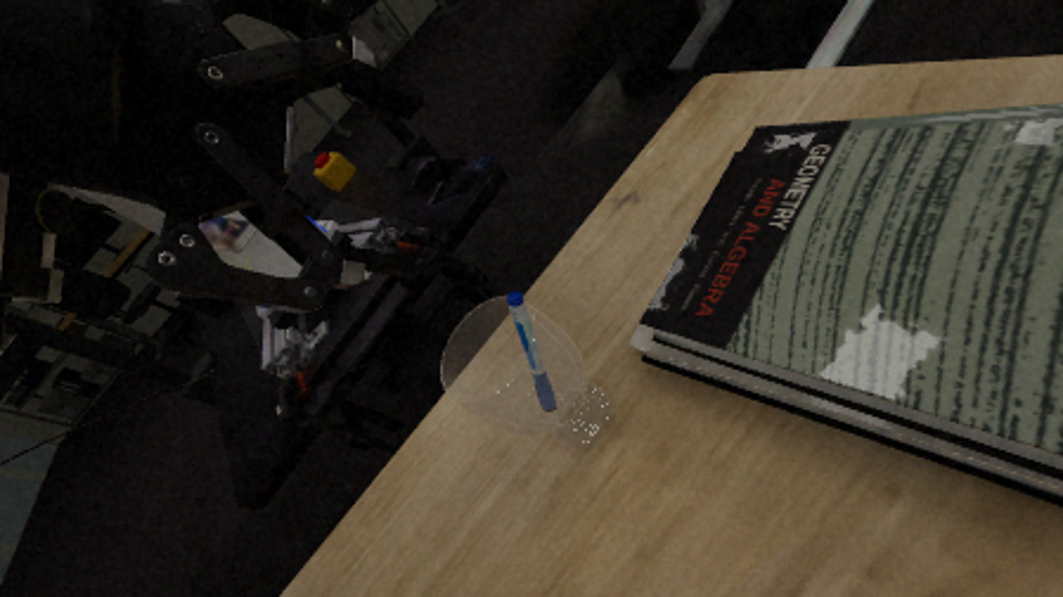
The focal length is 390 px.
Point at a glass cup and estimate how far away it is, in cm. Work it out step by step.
Position in the image: (543, 377)
Edges: (494, 427), (565, 333)
Apparent size = √((565 - 494)² + (427 - 333)²) = 118 px
Actual size ≈ 7.7 cm
Distance = focal length · actual size / apparent size = 390 · 7.7 / 118 = 25.4 cm
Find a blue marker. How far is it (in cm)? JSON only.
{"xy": [526, 332], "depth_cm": 25.2}
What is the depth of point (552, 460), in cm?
34.6
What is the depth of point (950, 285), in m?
0.20
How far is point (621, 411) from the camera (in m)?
0.33
